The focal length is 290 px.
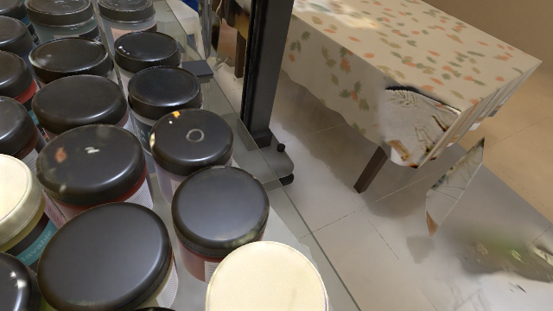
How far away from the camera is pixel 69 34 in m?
0.346

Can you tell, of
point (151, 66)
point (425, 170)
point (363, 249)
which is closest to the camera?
point (151, 66)

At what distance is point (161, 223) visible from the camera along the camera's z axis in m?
0.184

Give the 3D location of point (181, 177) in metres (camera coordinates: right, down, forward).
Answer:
(-0.077, 0.018, 0.232)

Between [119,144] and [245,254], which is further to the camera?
[119,144]

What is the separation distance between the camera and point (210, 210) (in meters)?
0.195

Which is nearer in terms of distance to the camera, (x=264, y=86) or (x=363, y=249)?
(x=264, y=86)

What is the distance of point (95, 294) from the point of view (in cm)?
15.1

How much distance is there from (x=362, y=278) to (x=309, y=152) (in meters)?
0.754

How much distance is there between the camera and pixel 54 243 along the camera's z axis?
0.539ft

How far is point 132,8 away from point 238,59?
5.651 ft

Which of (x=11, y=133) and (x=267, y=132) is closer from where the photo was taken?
(x=11, y=133)

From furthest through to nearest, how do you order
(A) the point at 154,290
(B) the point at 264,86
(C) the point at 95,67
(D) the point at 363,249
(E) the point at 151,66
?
1. (D) the point at 363,249
2. (B) the point at 264,86
3. (E) the point at 151,66
4. (C) the point at 95,67
5. (A) the point at 154,290

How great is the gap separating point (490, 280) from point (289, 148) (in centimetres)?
119.4

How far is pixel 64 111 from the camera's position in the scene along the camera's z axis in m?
0.232

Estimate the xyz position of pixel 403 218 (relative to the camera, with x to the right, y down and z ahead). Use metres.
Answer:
(0.679, 0.334, 1.529)

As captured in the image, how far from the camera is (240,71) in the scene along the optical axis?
2.096 meters

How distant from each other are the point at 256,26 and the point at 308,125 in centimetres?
98.0

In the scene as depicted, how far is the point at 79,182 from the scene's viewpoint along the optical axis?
192mm

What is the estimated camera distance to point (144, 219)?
7.19 inches

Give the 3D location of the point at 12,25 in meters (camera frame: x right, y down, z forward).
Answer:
(-0.275, -0.135, 0.299)

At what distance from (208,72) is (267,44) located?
662 millimetres

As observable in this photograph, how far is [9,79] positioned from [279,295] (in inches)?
11.26
